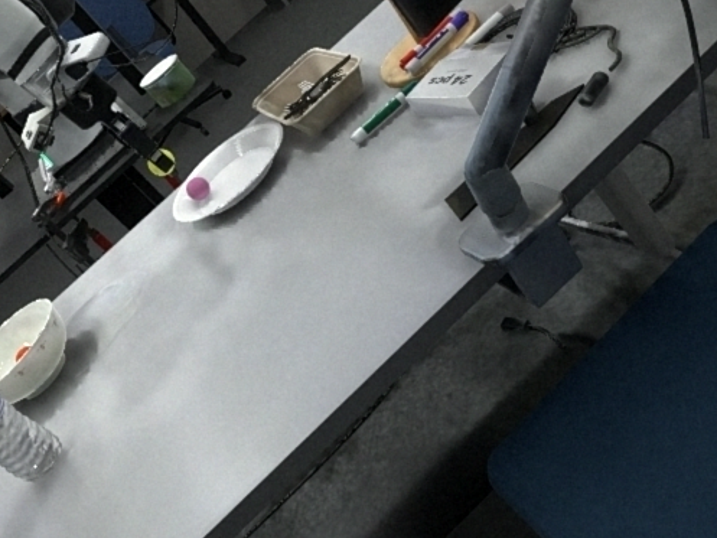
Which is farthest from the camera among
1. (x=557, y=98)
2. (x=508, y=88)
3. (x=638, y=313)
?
(x=638, y=313)

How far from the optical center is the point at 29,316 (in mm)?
1100

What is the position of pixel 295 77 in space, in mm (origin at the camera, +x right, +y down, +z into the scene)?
(-112, -339, 1218)

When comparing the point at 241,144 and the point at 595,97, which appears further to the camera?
the point at 241,144

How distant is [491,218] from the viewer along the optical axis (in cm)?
64.6

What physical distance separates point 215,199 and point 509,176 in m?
0.634

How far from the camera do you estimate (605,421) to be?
82.1 centimetres

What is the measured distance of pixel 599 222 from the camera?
166.0cm

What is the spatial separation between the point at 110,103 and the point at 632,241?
0.972 meters

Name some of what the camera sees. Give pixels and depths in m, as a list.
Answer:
- clear water bottle [15,433]: 0.827 m
- white plate [231,179]: 1.157 m
- green tub [172,84]: 1.476 m
- white bowl [31,381]: 0.984 m

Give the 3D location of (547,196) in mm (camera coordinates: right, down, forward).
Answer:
(175, -68, 660)

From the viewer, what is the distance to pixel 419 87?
915 millimetres

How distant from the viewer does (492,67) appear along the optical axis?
83.7 centimetres

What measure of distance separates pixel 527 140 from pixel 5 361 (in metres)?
0.859

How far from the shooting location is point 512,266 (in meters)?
0.667

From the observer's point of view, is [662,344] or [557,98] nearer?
[557,98]

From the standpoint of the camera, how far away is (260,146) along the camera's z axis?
1.178 m
